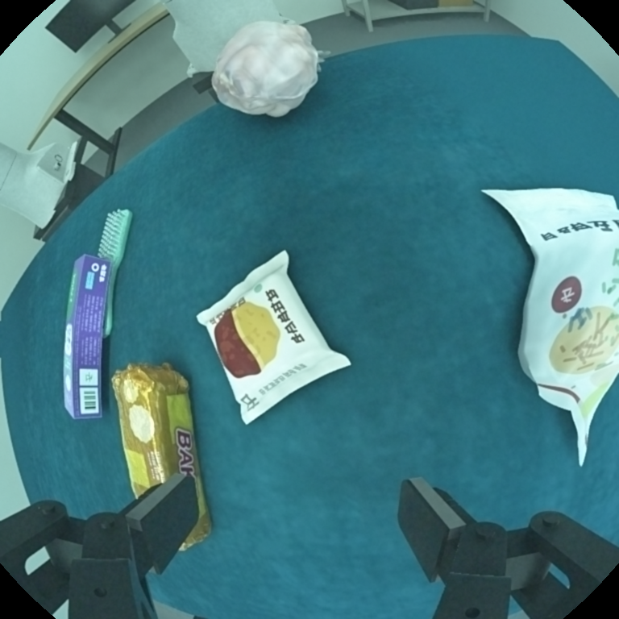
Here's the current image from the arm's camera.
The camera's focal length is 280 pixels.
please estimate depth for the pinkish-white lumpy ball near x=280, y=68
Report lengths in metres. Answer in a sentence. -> Relative to the camera, the pinkish-white lumpy ball near x=280, y=68 sits at a depth of 0.168 m.
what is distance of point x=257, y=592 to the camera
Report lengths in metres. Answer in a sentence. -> In camera coordinates, point x=257, y=592 has a depth of 0.176 m.
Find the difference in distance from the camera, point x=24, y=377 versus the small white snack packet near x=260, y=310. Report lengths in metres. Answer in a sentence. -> Point x=24, y=377 sits deeper in the scene than the small white snack packet near x=260, y=310, by 0.169 m.
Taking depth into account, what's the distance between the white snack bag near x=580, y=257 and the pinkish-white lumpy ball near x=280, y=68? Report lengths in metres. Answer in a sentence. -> The straight-line distance between the white snack bag near x=580, y=257 and the pinkish-white lumpy ball near x=280, y=68 is 0.269 m.
